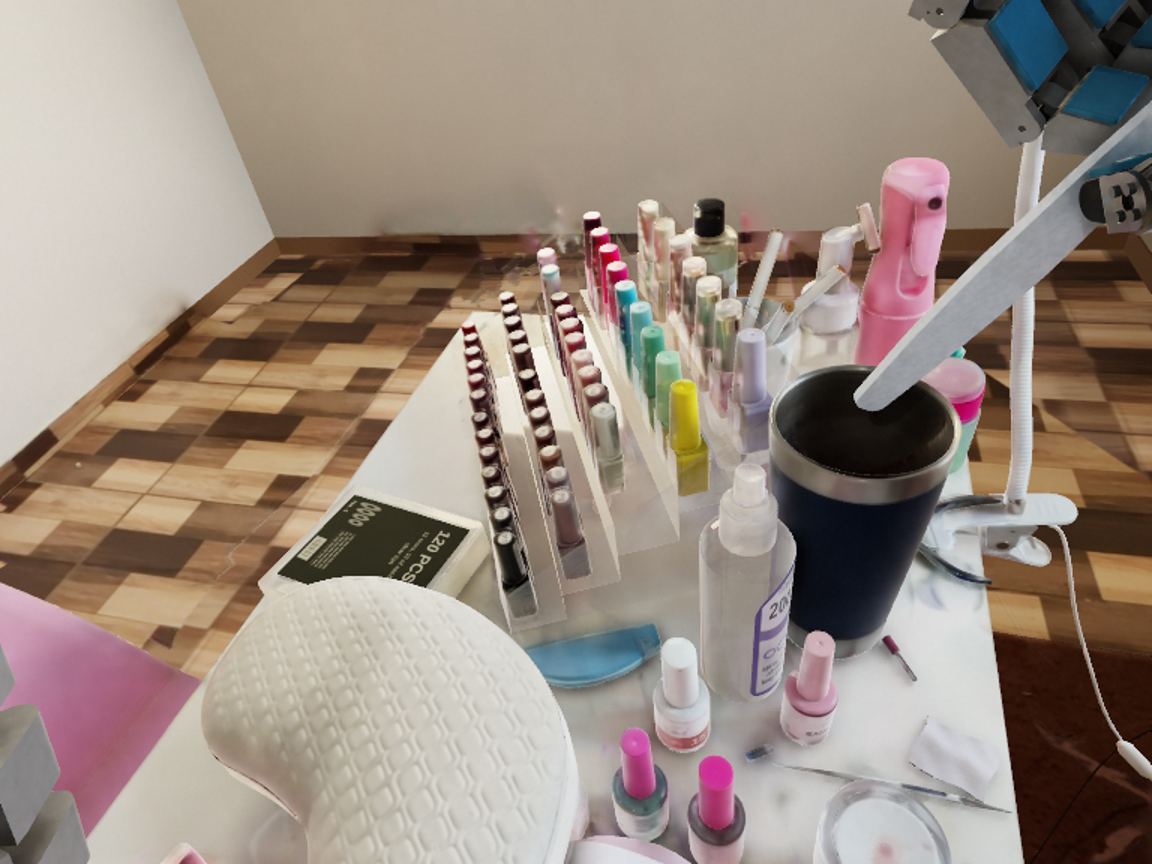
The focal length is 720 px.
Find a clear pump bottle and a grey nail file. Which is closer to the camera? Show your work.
Clear pump bottle: pixel (758, 596), depth ~ 36.6 cm
Grey nail file: pixel (1008, 257), depth ~ 28.6 cm
Comparison: 28.6 < 36.6
Closer to the camera: grey nail file
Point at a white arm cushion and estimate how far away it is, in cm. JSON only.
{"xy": [413, 776], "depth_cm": 29.1}
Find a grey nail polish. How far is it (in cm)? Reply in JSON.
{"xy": [605, 471], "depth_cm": 49.0}
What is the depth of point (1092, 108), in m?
0.260
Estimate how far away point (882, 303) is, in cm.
55.2
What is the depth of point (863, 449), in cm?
42.9
